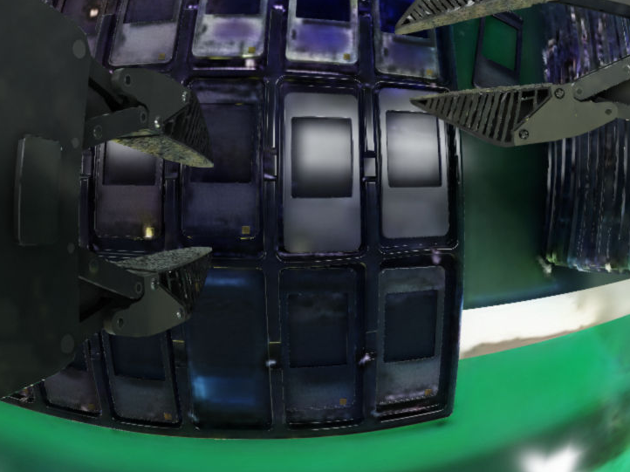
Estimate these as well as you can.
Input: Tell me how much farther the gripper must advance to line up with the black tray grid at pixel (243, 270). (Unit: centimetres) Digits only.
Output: 4.0
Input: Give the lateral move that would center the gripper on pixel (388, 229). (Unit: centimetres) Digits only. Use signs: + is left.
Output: -10.4
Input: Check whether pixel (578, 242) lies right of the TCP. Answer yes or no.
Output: yes
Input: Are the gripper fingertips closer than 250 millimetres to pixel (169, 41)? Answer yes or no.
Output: yes
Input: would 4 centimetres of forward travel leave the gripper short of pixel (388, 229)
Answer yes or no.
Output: yes
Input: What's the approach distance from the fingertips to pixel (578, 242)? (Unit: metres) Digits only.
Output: 0.093
